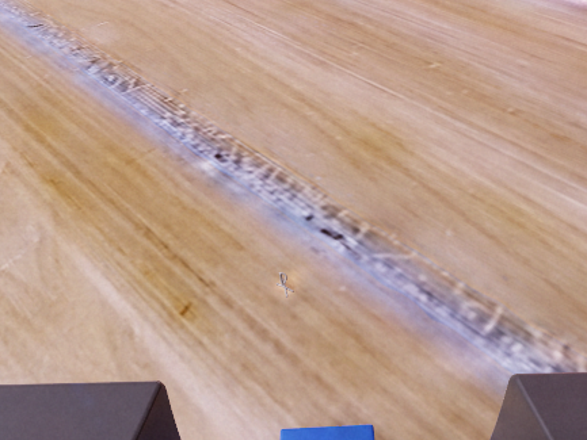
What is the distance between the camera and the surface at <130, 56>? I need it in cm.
36.8 cm
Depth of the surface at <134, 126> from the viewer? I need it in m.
0.311 m
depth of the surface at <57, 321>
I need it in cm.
22.4 cm
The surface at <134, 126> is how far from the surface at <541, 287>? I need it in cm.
22.6 cm
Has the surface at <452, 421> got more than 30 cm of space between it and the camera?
no
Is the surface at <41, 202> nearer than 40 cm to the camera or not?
yes
